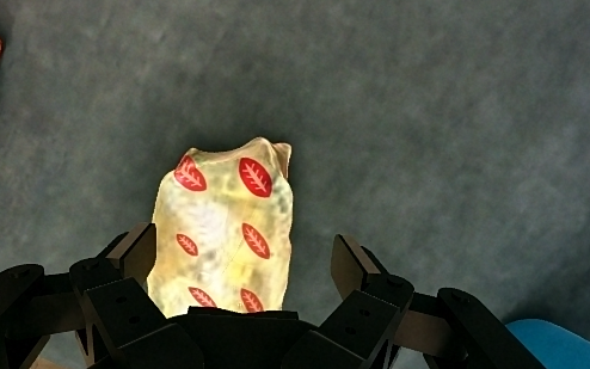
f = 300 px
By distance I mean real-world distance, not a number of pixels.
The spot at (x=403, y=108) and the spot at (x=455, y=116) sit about 31 mm from each other.
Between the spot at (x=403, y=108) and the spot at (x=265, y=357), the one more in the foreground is the spot at (x=265, y=357).
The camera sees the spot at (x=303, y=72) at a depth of 166 mm.
